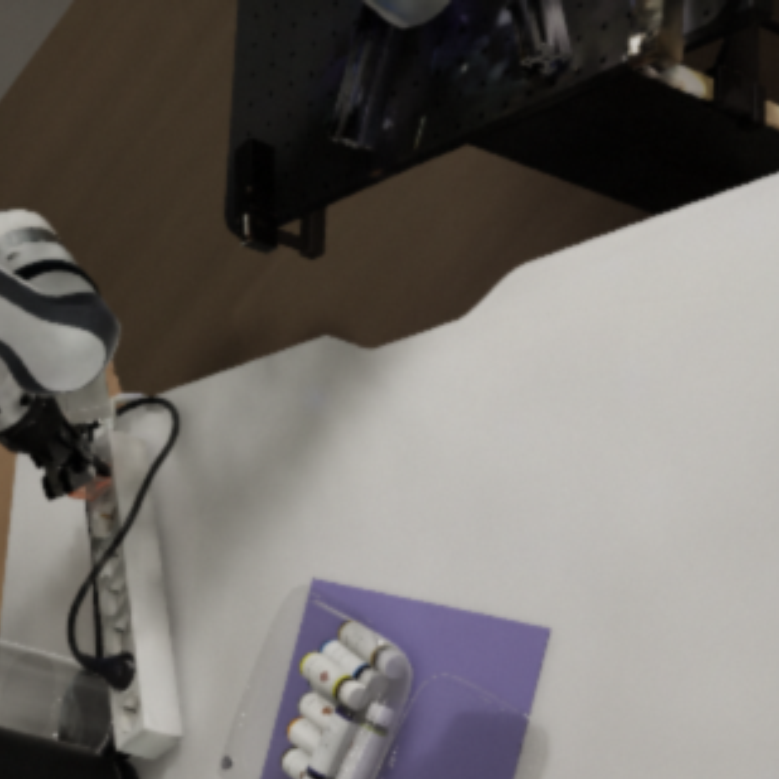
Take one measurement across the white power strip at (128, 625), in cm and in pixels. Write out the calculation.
True size ~ 6.2 cm
Edge pixels: (101, 629), (168, 620)
Size in pixels = sqrt((168 - 101)**2 + (629 - 620)**2) = 68 px
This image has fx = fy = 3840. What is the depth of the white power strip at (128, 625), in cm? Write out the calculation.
Depth = focal length * true size / size in pixels = 3840 * 6.2 / 68 = 350.1 cm
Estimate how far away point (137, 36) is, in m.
5.222
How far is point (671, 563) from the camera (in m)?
2.924
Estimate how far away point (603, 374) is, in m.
3.046
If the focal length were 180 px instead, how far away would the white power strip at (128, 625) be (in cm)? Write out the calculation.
Depth = focal length * true size / size in pixels = 180 * 6.2 / 68 = 16.4 cm
